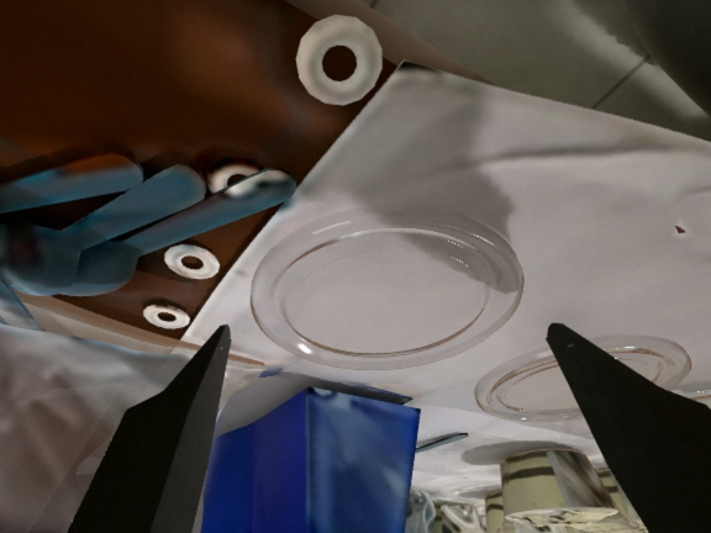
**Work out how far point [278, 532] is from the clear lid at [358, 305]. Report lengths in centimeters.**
about 10.4 centimeters

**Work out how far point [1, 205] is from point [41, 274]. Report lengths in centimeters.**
about 1.8 centimeters

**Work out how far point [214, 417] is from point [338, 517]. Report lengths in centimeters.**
about 8.0 centimeters

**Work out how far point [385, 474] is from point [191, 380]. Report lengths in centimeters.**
about 10.8 centimeters

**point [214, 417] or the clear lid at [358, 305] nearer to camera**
point [214, 417]

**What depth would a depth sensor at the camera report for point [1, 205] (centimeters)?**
about 8.2 centimeters

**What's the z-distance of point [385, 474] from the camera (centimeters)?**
about 15.8 centimeters

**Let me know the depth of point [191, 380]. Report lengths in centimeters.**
about 8.1 centimeters

